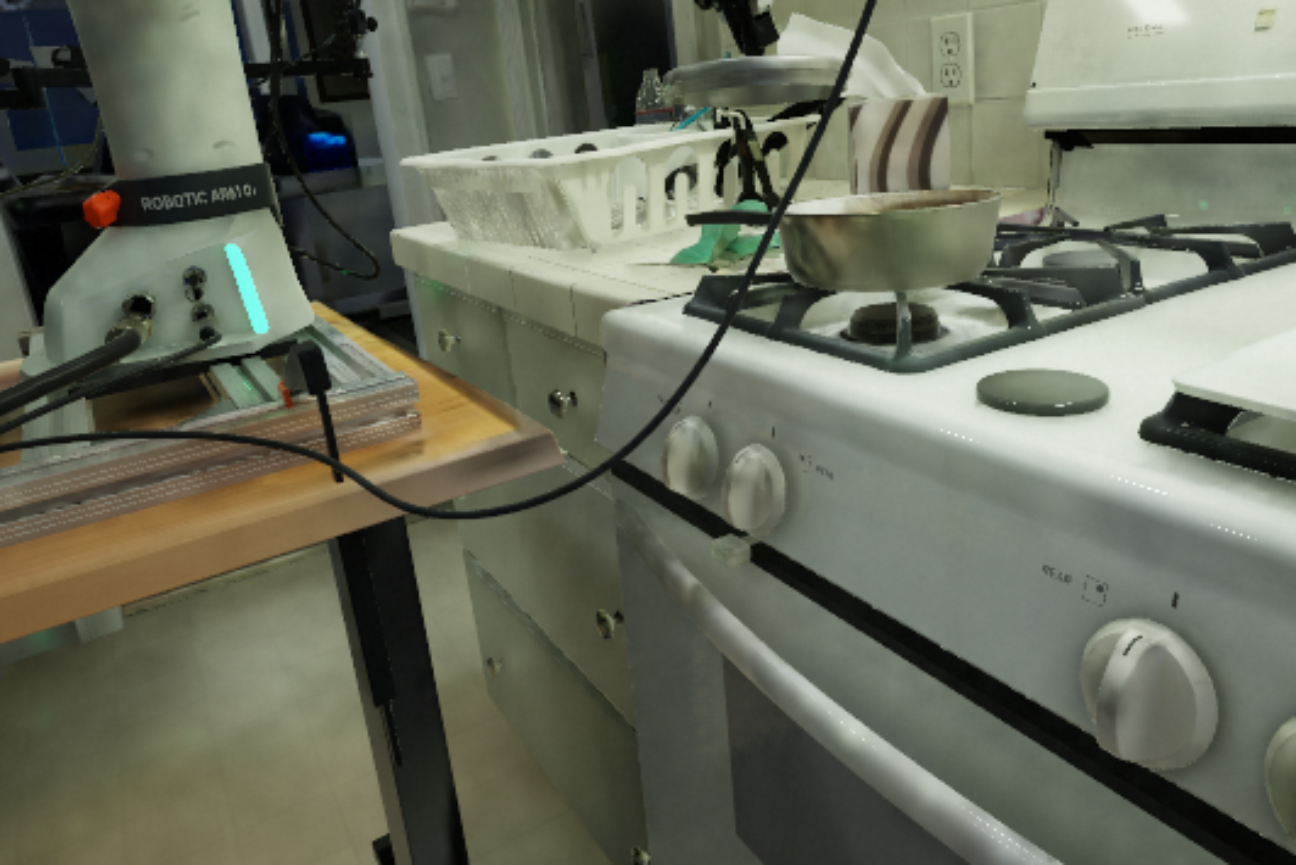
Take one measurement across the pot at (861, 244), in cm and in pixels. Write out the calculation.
Physical size ~ 14.7 cm
Edges: (779, 241), (993, 241)
Size in pixels = 993 - 779 = 214 px
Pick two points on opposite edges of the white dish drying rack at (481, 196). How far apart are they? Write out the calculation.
Physical size ~ 37.3 cm
Edges: (443, 212), (738, 172)
Size in pixels = sqrt((738 - 443)**2 + (212 - 172)**2) = 298 px
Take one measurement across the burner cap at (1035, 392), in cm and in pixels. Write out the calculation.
Physical size ~ 6.6 cm
Edges: (974, 392), (1110, 392)
Size in pixels = 1110 - 974 = 136 px
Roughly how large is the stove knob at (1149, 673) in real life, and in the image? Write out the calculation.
Physical size ~ 5.5 cm
Edges: (1149, 621), (1149, 767)
Size in pixels = 767 - 621 = 146 px
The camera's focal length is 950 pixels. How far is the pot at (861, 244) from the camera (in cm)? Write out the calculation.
Depth = focal length * physical size / size in pixels = 950 * 14.7 / 214 = 65.3 cm
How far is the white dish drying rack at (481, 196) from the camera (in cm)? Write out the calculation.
Depth = focal length * physical size / size in pixels = 950 * 37.3 / 298 = 118.9 cm
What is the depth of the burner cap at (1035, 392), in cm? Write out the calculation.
Depth = focal length * physical size / size in pixels = 950 * 6.6 / 136 = 46.1 cm
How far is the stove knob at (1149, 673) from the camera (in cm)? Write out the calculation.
Depth = focal length * physical size / size in pixels = 950 * 5.5 / 146 = 35.8 cm
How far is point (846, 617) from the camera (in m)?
0.542
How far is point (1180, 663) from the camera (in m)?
0.354
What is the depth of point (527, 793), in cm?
155.6
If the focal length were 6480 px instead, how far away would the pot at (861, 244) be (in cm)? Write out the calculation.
Depth = focal length * physical size / size in pixels = 6480 * 14.7 / 214 = 445.1 cm
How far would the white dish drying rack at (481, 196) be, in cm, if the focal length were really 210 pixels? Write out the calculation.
Depth = focal length * physical size / size in pixels = 210 * 37.3 / 298 = 26.3 cm
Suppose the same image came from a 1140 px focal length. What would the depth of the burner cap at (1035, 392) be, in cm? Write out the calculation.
Depth = focal length * physical size / size in pixels = 1140 * 6.6 / 136 = 55.3 cm
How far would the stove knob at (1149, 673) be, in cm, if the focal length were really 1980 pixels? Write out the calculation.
Depth = focal length * physical size / size in pixels = 1980 * 5.5 / 146 = 74.6 cm
